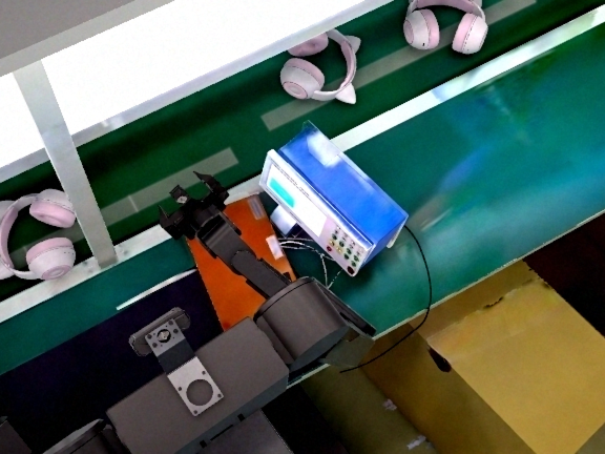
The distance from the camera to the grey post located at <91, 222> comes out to 172 centimetres.
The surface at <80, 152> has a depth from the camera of 204 centimetres.
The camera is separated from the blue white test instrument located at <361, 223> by 180 centimetres.
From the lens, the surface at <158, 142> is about 206 centimetres away.
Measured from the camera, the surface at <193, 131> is 207 centimetres away.
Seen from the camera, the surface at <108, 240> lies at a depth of 182 centimetres.
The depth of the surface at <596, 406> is 202 centimetres.
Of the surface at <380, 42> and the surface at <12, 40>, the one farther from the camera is the surface at <380, 42>.
